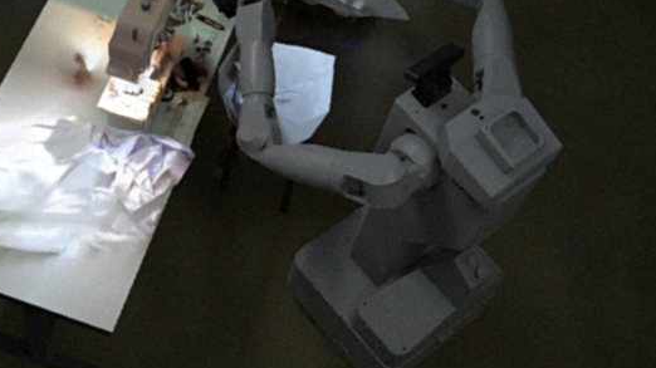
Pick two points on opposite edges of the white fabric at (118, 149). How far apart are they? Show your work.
Physical size: about 30.0 cm
Edges: (86, 126), (170, 187)
Size in pixels = sqrt((170 - 86)^2 + (187 - 126)^2) = 104 px
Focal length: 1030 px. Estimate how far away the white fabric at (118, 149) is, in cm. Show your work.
Depth = focal length * physical size / size in pixels = 1030 * 30.0 / 104 = 297.1 cm
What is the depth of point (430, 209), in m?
2.820
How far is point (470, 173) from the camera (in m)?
2.507
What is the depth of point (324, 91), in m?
3.293
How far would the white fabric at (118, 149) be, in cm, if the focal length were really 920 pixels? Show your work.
Depth = focal length * physical size / size in pixels = 920 * 30.0 / 104 = 265.4 cm
